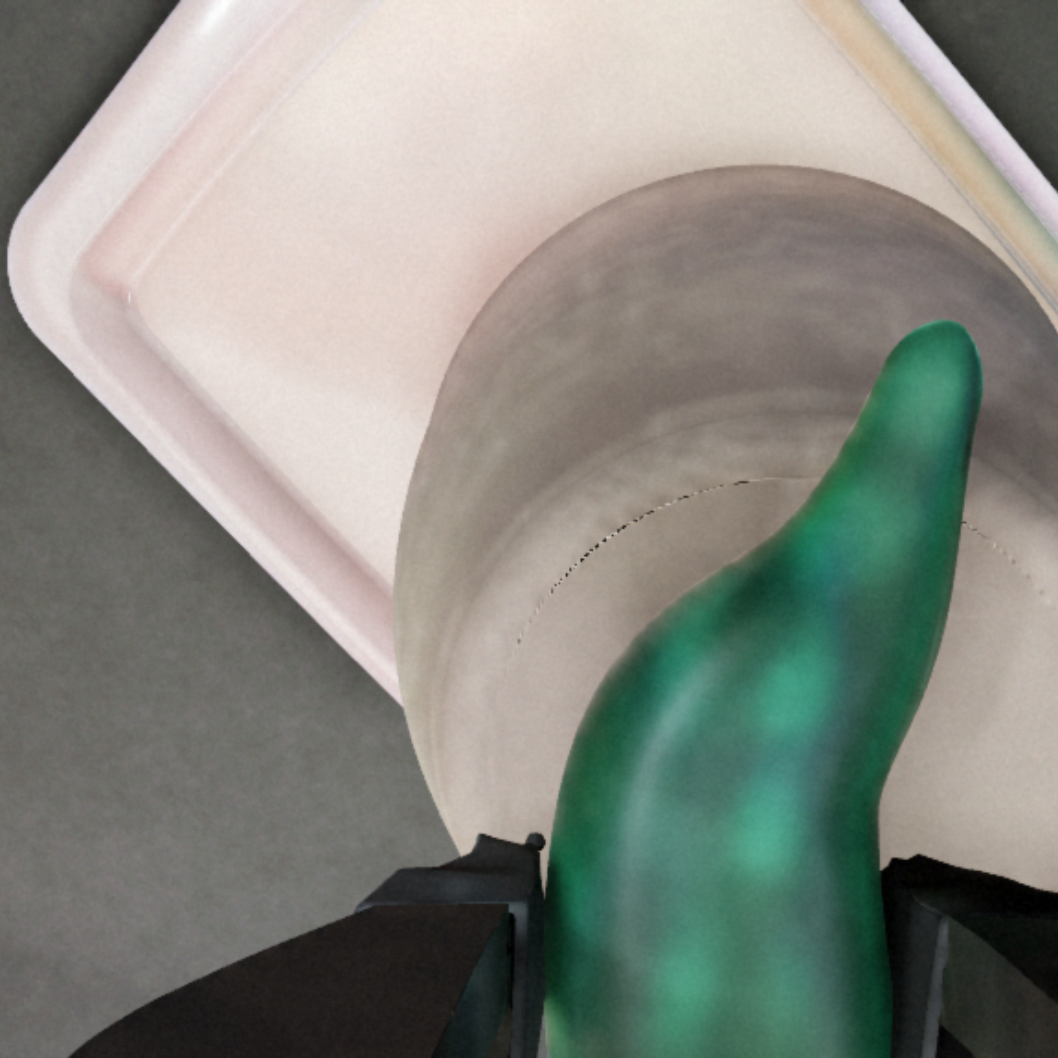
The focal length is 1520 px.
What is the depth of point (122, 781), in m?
0.30
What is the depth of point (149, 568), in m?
0.29
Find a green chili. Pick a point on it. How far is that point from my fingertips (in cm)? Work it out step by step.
Where the fingertips would meet: at (709, 885), depth ≈ 15.6 cm
Green chili: at (777, 904), depth ≈ 13.3 cm
Ahead = object depth − fingertip depth = 13.3 − 15.6 = -2.3 cm
Right of the fingertips ≈ 0.6 cm
Down from the fingertips ≈ -0.4 cm
Distance = √(ahead² + right² + down²) = √((-2.3)² + 0.6² + (-0.4)²) = 2.4 cm
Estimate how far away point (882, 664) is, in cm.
13.4
